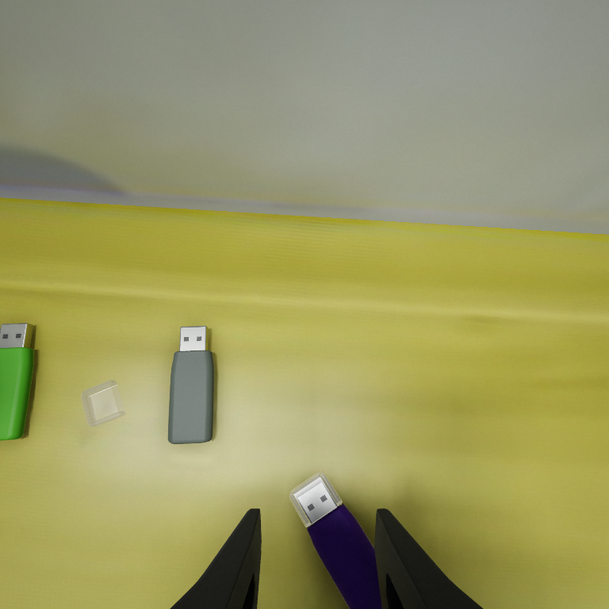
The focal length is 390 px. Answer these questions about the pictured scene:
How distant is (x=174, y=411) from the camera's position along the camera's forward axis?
0.547 ft

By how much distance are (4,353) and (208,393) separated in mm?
92

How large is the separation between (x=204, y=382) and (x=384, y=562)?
0.330 feet

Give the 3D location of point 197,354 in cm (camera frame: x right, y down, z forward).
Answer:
(-4.7, 2.2, 17.4)

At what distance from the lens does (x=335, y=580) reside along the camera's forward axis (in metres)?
0.151

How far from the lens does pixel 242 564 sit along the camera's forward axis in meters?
0.081

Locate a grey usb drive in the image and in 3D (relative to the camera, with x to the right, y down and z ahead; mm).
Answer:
(188,415), at (-49, 47, 166)

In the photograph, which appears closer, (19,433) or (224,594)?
(224,594)

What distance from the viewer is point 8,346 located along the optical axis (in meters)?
0.175

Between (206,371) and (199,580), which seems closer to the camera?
(199,580)

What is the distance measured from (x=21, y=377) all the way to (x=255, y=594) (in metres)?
0.139

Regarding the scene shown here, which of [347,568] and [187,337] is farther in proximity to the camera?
[187,337]

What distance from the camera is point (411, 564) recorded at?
8.0cm

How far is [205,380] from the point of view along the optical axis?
0.171 meters

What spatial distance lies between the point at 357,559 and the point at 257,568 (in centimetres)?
6.8

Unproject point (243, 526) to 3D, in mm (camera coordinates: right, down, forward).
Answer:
(-15, 55, 97)

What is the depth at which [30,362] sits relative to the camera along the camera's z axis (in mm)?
175

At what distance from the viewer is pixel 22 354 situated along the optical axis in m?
0.173
